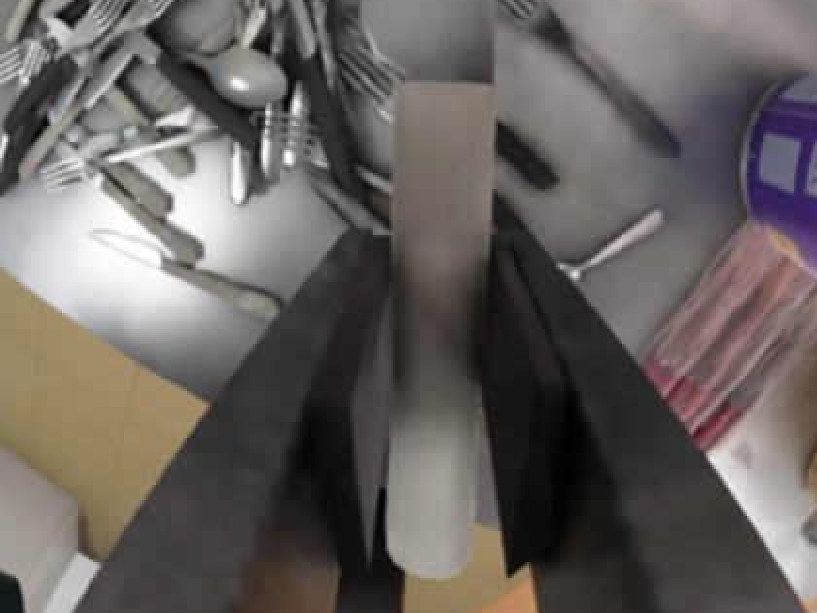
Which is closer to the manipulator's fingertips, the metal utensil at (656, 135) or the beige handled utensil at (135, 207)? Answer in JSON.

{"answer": "metal utensil"}

